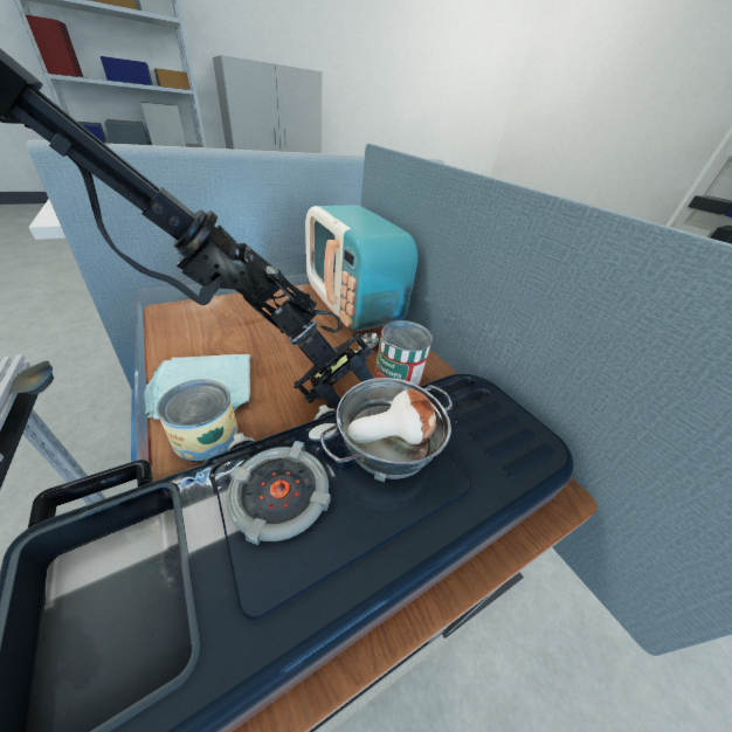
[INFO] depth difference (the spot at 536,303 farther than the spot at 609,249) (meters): 0.072
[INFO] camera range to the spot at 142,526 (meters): 0.261
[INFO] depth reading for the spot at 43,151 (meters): 0.463
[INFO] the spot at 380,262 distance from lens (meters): 0.457
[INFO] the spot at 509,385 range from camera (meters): 0.413
